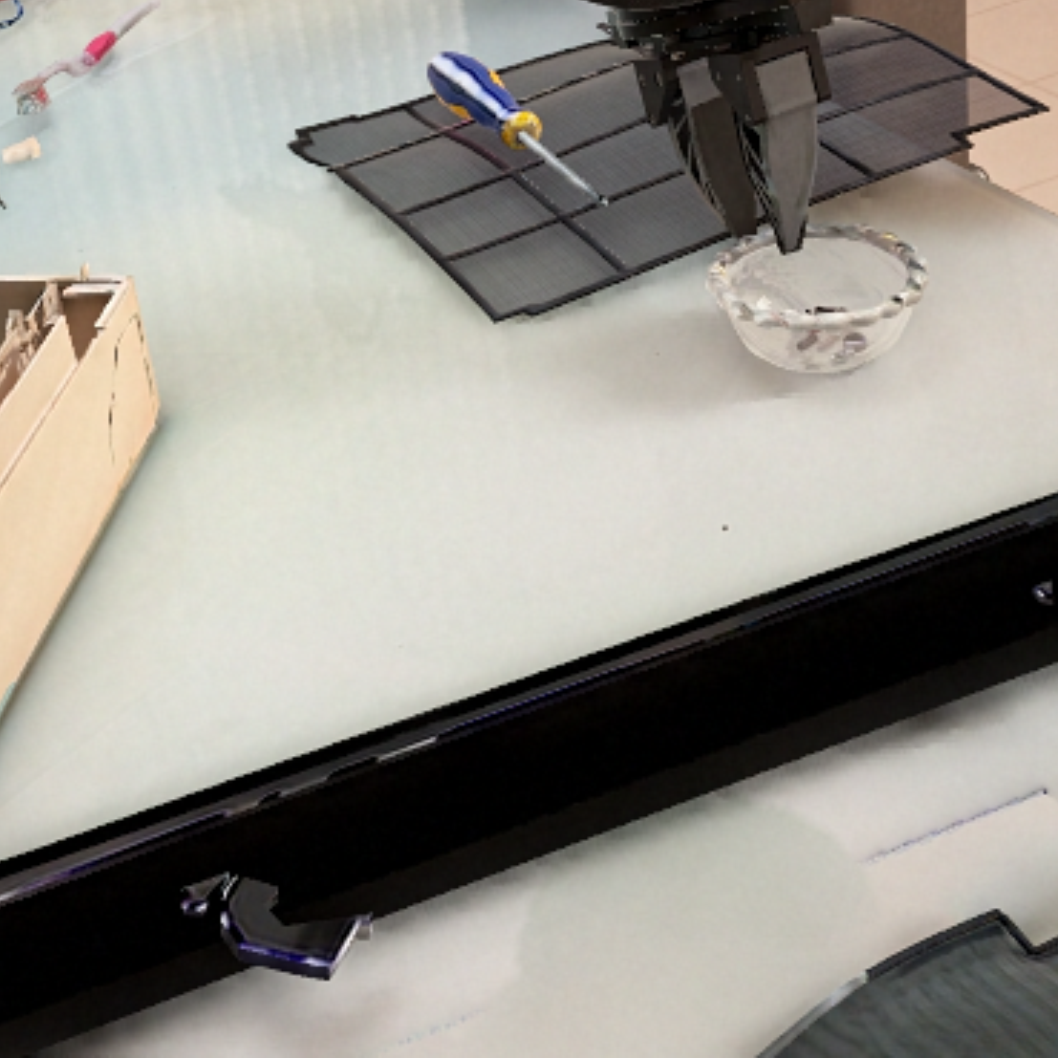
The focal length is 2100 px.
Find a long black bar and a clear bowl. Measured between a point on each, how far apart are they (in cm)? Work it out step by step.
Long black bar: pixel (176, 875), depth ≈ 62.9 cm
Clear bowl: pixel (898, 282), depth ≈ 88.2 cm
Gap across the image ≈ 34.1 cm
Depth gap = 88.2 - 62.9 = 25.3 cm
Distance = √(gap across the image² + depth gap²) = √(34.1² + 25.3²) = 42.5 cm
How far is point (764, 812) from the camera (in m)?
0.65
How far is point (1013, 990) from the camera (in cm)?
56.2
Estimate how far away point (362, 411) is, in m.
0.90
